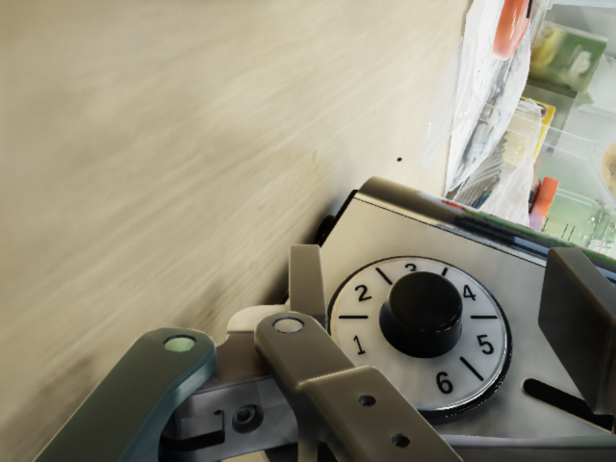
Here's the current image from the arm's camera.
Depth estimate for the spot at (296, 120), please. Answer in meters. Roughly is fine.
0.18

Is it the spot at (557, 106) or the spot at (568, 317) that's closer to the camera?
spot at (568, 317)

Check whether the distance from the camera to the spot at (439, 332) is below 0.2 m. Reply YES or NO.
YES

